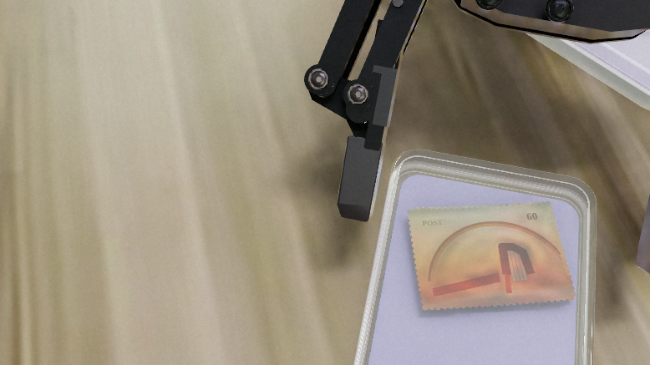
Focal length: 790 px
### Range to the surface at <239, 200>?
around 232 millimetres

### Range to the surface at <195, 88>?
around 255 millimetres

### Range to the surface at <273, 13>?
around 274 millimetres

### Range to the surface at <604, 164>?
around 242 millimetres

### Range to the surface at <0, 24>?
around 268 millimetres

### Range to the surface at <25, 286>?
around 216 millimetres

